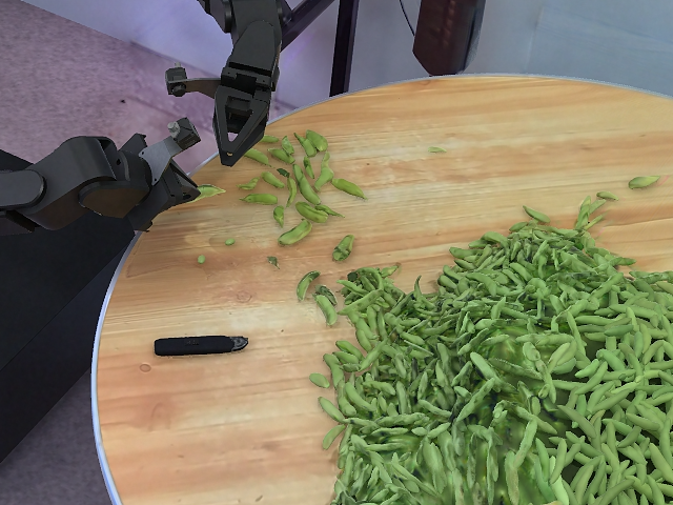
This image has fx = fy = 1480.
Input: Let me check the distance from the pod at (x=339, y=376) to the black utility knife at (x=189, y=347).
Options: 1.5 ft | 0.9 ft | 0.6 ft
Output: 0.6 ft
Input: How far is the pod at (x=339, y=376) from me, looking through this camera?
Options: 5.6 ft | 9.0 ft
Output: 5.6 ft
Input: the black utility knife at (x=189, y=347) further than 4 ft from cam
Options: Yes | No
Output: Yes
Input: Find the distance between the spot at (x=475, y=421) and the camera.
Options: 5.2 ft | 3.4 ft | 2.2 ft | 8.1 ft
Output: 5.2 ft
